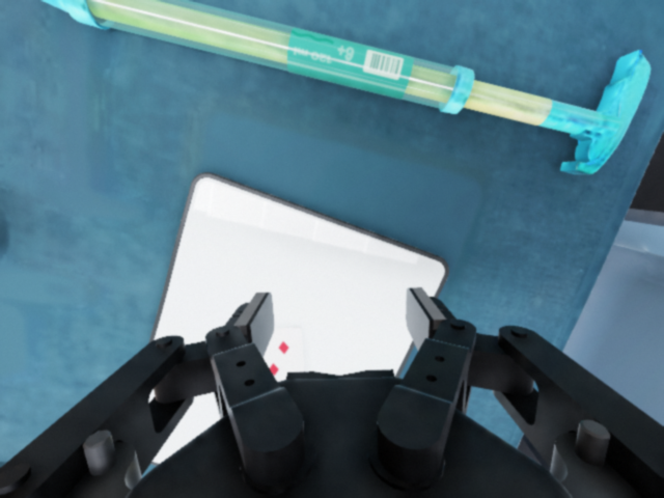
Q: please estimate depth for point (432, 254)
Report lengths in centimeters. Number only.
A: 25.1
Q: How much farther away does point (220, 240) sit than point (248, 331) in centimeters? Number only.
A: 13.4
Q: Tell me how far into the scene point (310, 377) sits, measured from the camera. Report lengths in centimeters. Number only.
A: 8.7
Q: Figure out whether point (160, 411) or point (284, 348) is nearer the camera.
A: point (160, 411)
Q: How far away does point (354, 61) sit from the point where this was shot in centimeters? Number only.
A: 19.8
